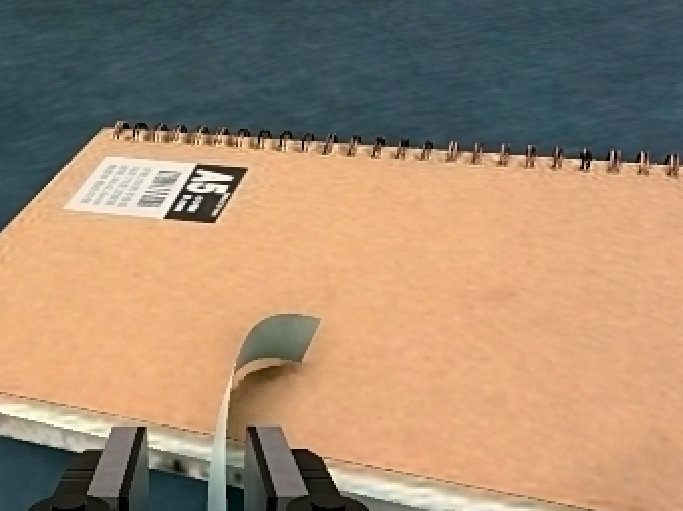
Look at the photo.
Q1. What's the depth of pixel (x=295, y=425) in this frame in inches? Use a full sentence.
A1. The depth of pixel (x=295, y=425) is 7.2 inches.

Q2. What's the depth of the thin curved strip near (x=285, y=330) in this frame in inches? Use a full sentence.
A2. The depth of the thin curved strip near (x=285, y=330) is 7.5 inches.

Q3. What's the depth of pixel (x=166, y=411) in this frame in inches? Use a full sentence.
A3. The depth of pixel (x=166, y=411) is 7.3 inches.

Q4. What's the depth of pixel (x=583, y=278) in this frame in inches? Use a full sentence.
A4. The depth of pixel (x=583, y=278) is 9.2 inches.

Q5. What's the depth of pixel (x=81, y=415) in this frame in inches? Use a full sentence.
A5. The depth of pixel (x=81, y=415) is 7.3 inches.

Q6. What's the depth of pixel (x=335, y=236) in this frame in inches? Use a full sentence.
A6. The depth of pixel (x=335, y=236) is 9.8 inches.

